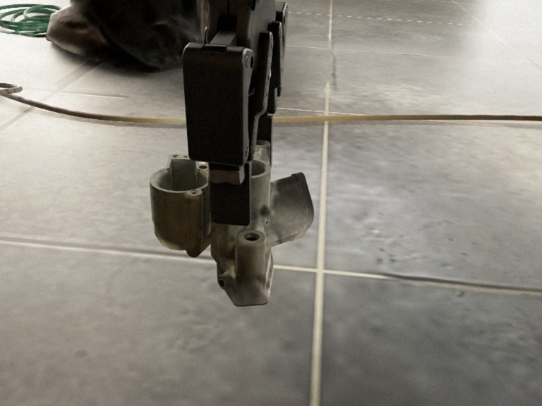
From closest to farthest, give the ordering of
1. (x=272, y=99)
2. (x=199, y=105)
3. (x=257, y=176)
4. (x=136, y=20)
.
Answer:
1. (x=199, y=105)
2. (x=257, y=176)
3. (x=272, y=99)
4. (x=136, y=20)

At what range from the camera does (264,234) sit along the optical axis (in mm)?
321

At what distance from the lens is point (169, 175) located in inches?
14.86

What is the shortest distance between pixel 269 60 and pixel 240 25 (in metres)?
0.031

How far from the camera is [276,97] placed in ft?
1.190

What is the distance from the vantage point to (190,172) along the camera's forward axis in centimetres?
39.0

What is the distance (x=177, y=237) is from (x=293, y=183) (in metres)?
0.078

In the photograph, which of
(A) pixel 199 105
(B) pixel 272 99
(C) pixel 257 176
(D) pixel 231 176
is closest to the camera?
(A) pixel 199 105

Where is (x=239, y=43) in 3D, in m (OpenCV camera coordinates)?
(-0.015, -0.075, 0.273)

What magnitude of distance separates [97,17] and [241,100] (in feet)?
2.663

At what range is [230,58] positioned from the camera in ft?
0.814

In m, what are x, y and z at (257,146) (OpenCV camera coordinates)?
(-0.008, -0.035, 0.363)

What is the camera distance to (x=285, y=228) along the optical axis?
35.6cm

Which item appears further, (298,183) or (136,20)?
(136,20)

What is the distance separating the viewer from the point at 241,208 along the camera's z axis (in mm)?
318

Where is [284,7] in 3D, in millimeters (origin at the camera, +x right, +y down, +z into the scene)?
(8, -120, 358)

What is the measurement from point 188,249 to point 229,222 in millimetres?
50

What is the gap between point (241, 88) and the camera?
0.836 ft

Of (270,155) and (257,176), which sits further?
(270,155)

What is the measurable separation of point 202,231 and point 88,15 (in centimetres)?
74.9

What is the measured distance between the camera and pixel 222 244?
33.9 cm

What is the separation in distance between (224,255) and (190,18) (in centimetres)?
78.2

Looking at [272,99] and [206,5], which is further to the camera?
[206,5]
